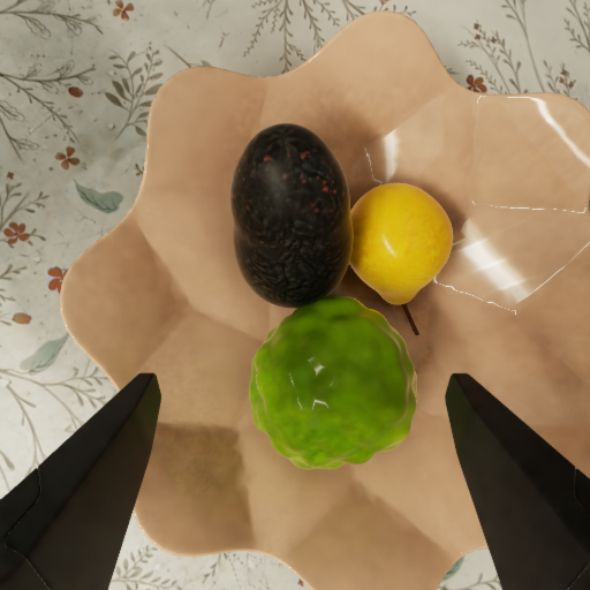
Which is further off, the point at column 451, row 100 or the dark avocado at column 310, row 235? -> point at column 451, row 100
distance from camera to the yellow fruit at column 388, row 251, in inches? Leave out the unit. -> 7.6
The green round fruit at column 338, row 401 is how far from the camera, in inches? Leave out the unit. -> 6.3
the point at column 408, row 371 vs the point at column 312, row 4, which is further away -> point at column 312, row 4
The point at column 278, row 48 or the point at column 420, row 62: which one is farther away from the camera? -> point at column 278, row 48
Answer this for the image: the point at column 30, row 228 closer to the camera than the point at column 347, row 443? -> No
